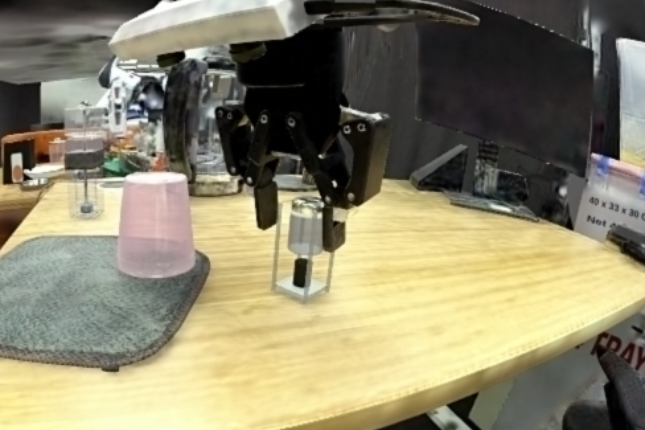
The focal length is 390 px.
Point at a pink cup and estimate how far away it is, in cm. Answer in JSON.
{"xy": [146, 218], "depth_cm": 31.0}
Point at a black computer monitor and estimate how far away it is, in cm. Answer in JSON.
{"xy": [488, 62], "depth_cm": 69.7}
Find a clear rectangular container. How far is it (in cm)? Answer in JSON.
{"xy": [81, 192], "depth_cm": 48.1}
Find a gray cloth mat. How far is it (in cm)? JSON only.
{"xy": [64, 274], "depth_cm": 32.2}
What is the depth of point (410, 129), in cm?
157.9
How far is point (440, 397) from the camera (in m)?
0.24
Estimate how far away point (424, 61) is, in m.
0.70
